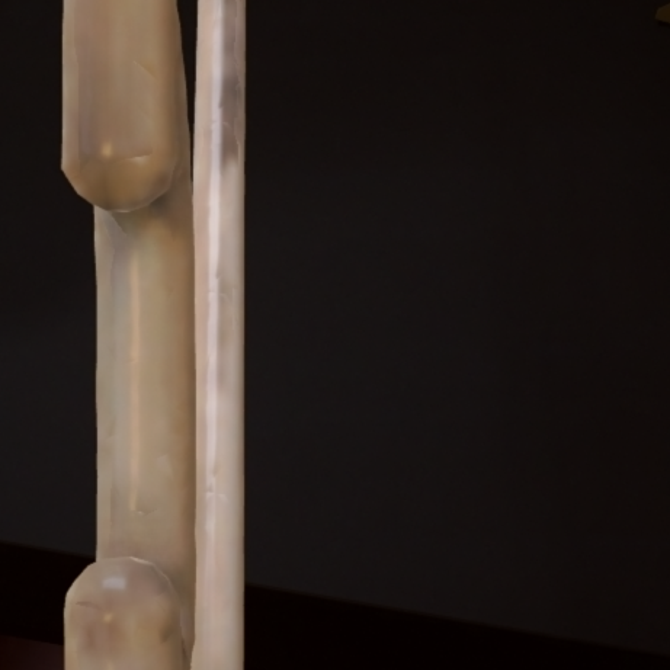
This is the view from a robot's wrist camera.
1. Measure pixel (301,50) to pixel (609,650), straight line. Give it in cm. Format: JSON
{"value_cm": 21.6}
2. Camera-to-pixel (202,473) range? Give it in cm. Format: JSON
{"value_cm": 17.6}
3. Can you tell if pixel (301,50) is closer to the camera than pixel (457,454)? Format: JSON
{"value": false}
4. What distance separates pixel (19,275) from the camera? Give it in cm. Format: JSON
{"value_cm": 43.5}
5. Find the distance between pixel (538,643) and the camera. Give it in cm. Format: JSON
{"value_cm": 37.0}
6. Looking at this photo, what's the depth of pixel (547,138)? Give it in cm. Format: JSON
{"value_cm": 46.1}
